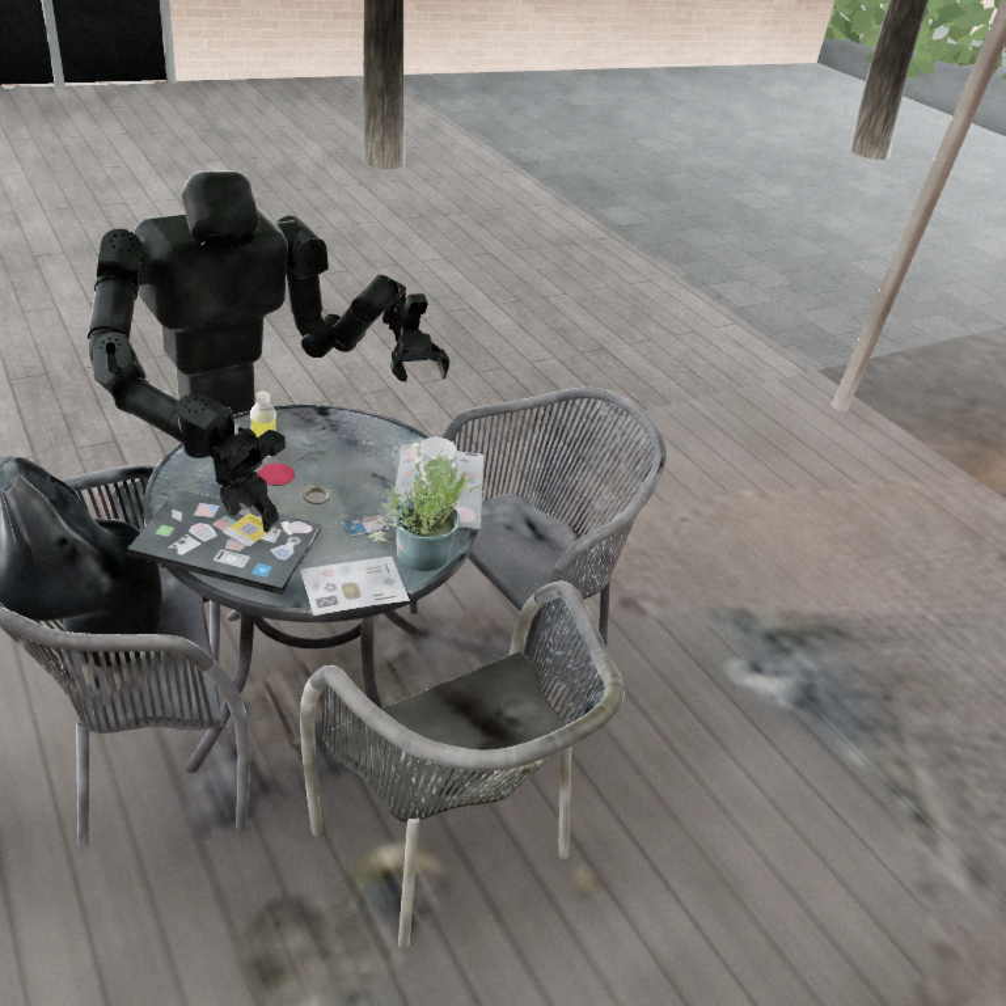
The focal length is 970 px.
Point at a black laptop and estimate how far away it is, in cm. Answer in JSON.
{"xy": [172, 532], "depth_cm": 211.2}
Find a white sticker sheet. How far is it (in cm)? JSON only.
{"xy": [388, 586], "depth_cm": 211.2}
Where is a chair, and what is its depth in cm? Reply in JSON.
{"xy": [178, 693], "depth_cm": 205.7}
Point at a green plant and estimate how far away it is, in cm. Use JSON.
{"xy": [417, 542], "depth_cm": 210.5}
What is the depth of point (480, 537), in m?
2.75
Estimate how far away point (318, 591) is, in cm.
206.9
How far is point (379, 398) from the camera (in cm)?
404.1
